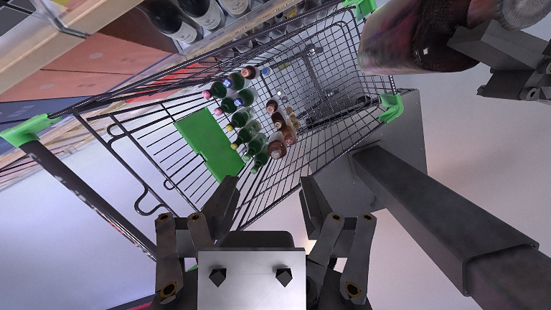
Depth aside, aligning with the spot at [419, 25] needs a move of 13 centimeters right and 14 centimeters up.
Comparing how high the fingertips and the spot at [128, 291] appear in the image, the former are higher.
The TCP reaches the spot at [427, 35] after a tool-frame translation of 13 centimeters right, 13 centimeters up and 2 centimeters forward.
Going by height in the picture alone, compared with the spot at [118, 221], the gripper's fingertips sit higher.
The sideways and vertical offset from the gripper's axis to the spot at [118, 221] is 36 centimeters left and 20 centimeters down.
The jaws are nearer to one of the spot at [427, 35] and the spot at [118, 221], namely the spot at [427, 35].
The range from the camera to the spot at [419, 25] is 15 centimeters.
